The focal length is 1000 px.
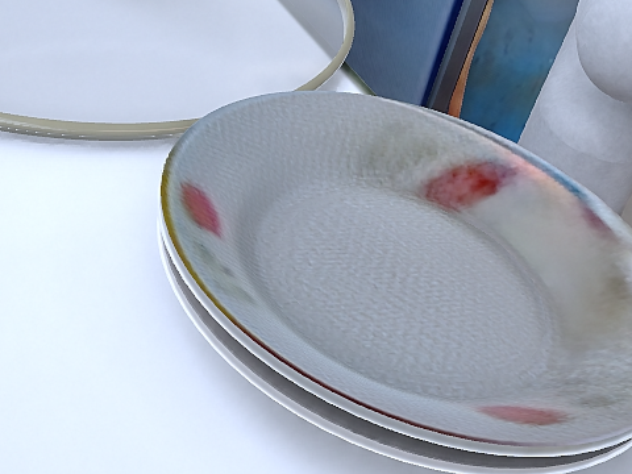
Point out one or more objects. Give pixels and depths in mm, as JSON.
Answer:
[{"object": "plate", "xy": [464, 240], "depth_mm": 414}]

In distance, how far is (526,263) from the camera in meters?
0.412

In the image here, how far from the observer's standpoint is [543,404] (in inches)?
13.05

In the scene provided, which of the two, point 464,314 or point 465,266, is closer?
point 464,314

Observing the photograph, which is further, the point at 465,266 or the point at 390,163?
the point at 390,163

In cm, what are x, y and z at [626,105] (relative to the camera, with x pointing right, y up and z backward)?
(25.6, 10.8, -81.9)

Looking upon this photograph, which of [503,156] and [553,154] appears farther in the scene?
[553,154]

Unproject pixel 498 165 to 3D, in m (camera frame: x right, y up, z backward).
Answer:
(0.081, 0.032, -0.442)

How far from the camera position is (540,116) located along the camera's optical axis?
0.840m

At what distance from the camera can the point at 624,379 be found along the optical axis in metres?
0.344

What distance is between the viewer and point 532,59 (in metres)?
1.202

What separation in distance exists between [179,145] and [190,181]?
0.057 feet

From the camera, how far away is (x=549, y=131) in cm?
83.0

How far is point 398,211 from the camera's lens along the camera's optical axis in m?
0.418

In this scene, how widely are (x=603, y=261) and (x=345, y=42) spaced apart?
199 mm

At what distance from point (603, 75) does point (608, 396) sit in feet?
1.382

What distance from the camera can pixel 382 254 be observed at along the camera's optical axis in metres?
0.391

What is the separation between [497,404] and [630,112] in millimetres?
548
